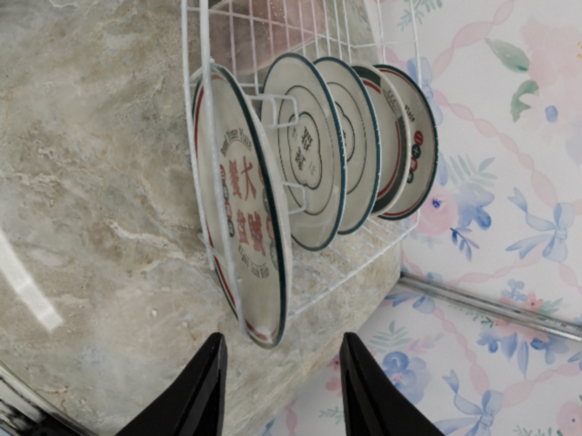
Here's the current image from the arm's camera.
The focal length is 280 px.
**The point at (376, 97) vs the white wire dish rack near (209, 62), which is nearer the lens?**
white wire dish rack near (209, 62)

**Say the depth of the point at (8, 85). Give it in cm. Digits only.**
11.9

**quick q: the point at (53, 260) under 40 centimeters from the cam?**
yep

